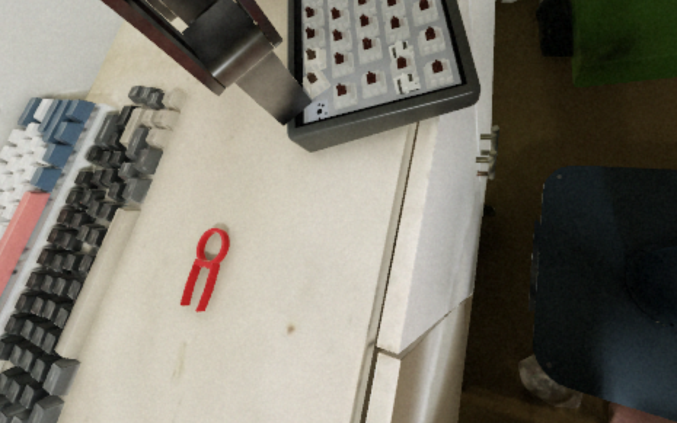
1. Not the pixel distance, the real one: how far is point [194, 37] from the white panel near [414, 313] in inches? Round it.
I get 6 in.
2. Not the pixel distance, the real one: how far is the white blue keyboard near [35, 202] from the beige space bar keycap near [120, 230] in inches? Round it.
I get 4 in.
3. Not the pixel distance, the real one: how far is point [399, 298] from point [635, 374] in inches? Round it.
I get 30 in.
